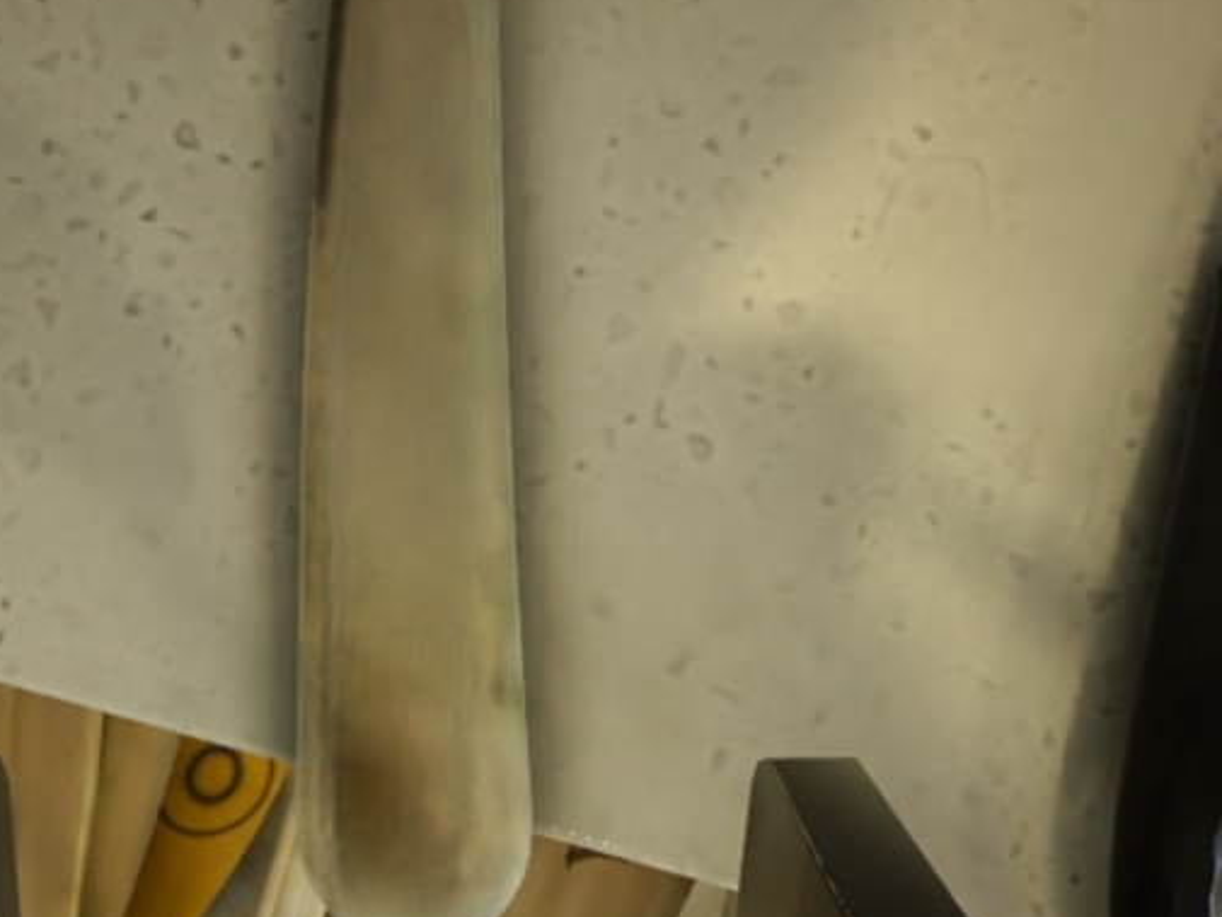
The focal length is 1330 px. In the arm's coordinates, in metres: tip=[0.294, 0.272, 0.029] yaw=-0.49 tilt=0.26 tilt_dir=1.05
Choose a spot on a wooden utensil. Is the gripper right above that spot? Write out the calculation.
Wooden utensil: pixel (414, 131)
Spot straight below the gripper: (412, 746)
Gap right in the image ≈ 0.001 m
Gap up in the image ≈ 0.072 m
Image right, in the arm's axes = (cos(yaw), sin(yaw)) = (cos(-0.49), sin(-0.49)) = (0.882, -0.471)
Image up, in the arm's axes = (-sin(yaw), cos(yaw)) = (0.471, 0.882)
Move = gap right × image right + gap up × image up = 0.001 × (0.882, -0.471) + 0.072 × (0.471, 0.882) = (0.035, 0.063) m
Target = tip + move = (0.294, 0.272) + (0.035, 0.063) = (0.329, 0.335) m
Length of the move = √(0.035² + 0.063²) = 0.072 m
Lined up (within 0.02 m)? 0.072 ≥ 0.02, so no
